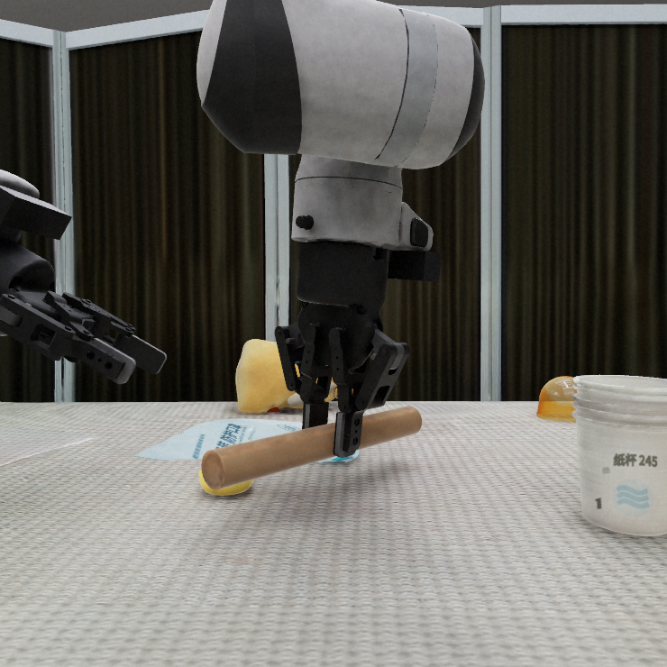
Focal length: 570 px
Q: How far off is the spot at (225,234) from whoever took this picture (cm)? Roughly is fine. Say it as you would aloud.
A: One hundred seven centimetres.
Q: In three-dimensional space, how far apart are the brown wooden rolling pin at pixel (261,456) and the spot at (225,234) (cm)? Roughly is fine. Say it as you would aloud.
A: Seventy-two centimetres.
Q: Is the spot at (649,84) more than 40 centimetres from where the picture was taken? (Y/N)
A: Y.
